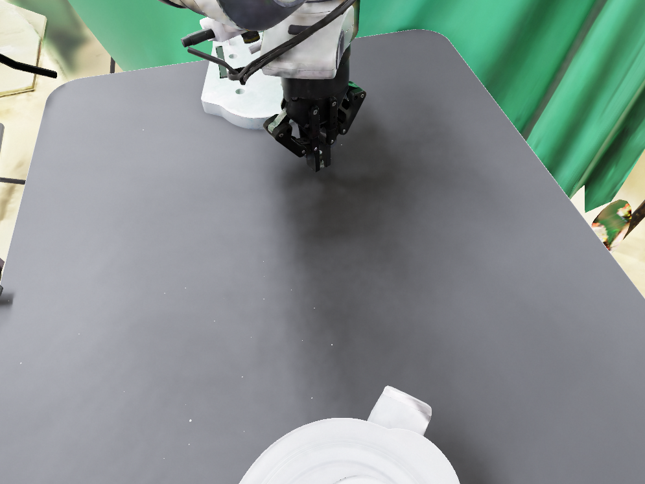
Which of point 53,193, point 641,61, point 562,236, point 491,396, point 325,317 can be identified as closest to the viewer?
point 491,396

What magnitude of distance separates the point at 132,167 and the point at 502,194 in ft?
1.635

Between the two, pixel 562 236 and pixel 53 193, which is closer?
pixel 562 236

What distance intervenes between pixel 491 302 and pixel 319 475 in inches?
13.79

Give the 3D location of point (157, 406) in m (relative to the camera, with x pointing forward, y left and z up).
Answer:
(0.391, 0.156, -0.156)

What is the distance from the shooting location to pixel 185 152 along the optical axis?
59.2cm

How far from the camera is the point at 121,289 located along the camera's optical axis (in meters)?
0.464

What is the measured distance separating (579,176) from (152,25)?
96.2 centimetres

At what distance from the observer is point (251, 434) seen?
0.375 m

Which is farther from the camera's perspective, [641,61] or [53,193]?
[641,61]

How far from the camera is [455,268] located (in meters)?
0.472

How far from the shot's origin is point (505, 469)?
1.167 ft

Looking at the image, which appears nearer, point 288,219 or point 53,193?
point 288,219

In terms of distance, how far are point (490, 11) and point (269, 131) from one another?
51.0cm

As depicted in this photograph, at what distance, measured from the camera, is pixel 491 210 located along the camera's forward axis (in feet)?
1.706

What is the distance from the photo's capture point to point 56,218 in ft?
1.728

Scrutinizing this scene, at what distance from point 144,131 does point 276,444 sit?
0.579m

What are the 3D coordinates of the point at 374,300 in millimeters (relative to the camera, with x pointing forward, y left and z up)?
(450, -56, -64)

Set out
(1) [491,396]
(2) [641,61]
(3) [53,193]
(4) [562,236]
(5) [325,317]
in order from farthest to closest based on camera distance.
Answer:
(2) [641,61] > (3) [53,193] > (4) [562,236] > (5) [325,317] > (1) [491,396]

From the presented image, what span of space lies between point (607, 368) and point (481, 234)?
0.603 ft

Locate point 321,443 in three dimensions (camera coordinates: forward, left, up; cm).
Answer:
(15.6, 0.0, -7.6)

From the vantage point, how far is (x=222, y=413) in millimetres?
386

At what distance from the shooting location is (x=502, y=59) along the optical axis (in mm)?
776
